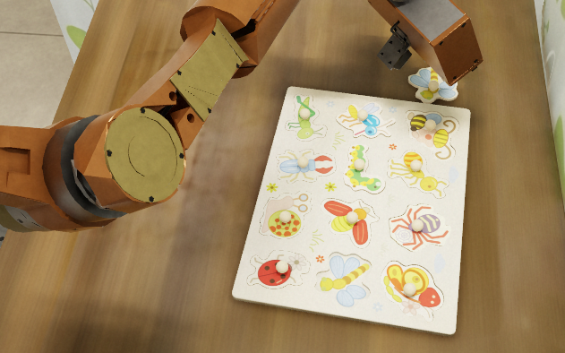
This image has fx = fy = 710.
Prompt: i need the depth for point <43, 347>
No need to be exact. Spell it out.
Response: Twenty-seven inches

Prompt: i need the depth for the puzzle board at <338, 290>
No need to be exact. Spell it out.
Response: Twenty-eight inches

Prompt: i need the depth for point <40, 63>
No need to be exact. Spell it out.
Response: Seventy-nine inches

